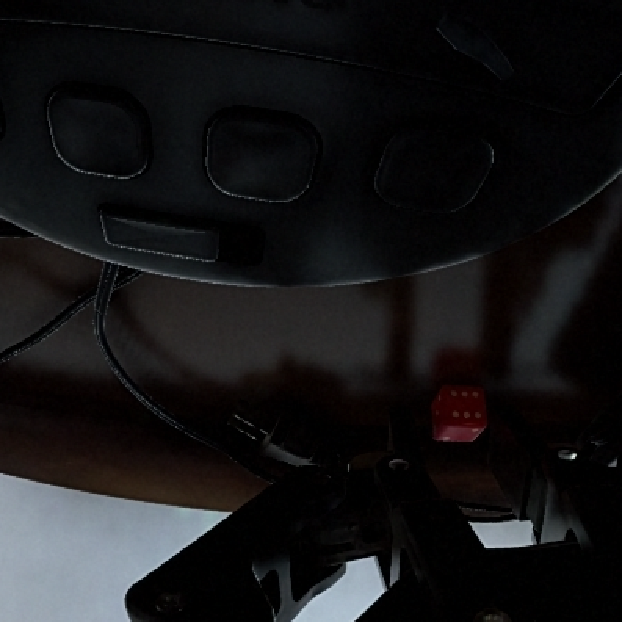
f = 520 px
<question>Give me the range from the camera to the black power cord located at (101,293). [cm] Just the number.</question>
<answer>11.7</answer>
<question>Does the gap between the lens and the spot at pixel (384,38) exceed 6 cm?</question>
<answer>No.</answer>
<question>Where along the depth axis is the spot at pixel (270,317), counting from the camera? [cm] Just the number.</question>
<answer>13.2</answer>
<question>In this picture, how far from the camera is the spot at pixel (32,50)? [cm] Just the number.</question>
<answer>3.5</answer>
